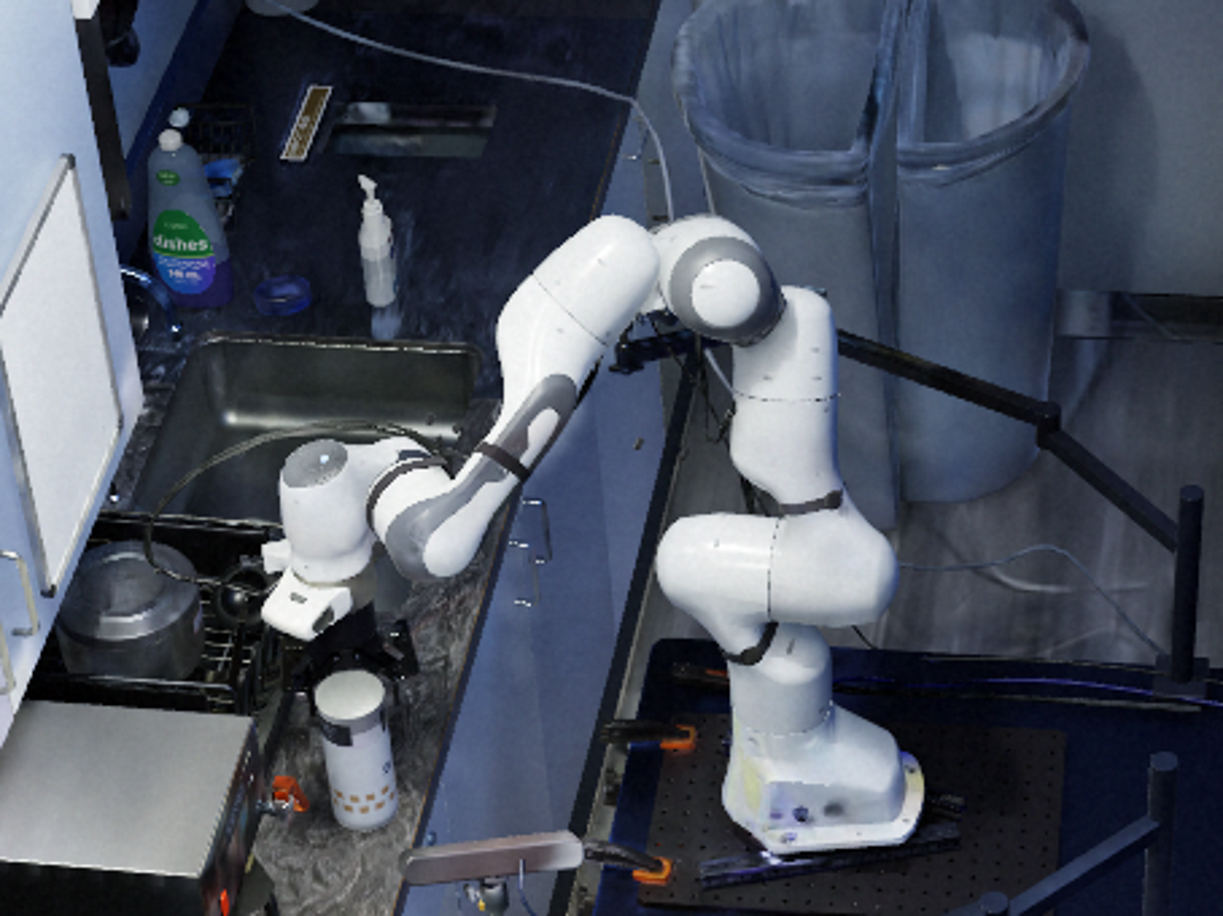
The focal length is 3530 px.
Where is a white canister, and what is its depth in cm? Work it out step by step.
Position in the image: (362, 723)
Edge pixels: (326, 756), (390, 747)
Size in pixels = sqrt((390 - 326)^2 + (756 - 747)^2) = 65 px
Actual size ≈ 7.1 cm
Distance = focal length * actual size / size in pixels = 3530 * 7.1 / 65 = 385.6 cm
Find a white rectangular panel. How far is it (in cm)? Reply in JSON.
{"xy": [30, 410], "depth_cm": 342.6}
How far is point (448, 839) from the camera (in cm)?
415.6
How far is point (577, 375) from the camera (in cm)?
363.0
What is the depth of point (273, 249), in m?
4.789
